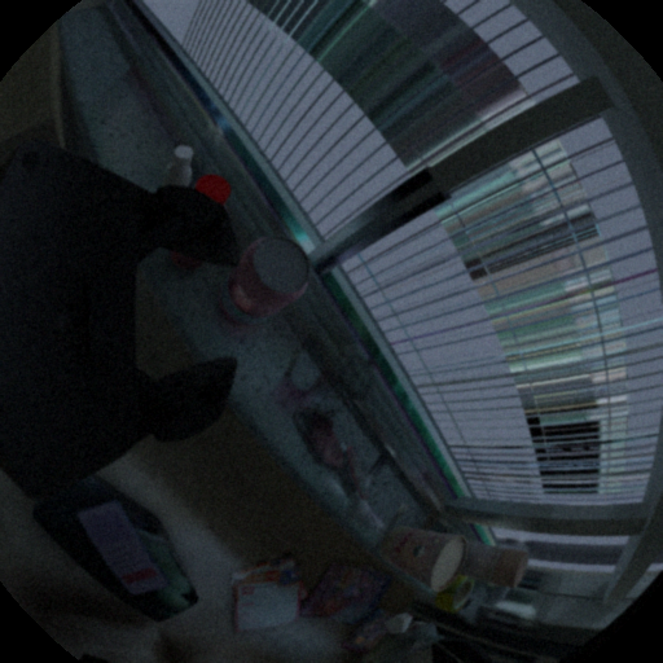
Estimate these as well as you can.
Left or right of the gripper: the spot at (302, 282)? right
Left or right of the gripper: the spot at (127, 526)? left
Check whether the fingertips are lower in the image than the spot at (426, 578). no
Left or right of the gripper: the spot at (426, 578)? right
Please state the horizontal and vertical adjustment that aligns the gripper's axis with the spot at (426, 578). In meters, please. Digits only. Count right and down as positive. [0.190, 0.349]
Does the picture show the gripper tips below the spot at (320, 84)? yes
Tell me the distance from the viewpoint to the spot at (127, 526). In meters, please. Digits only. 0.254
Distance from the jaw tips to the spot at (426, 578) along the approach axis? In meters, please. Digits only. 0.068
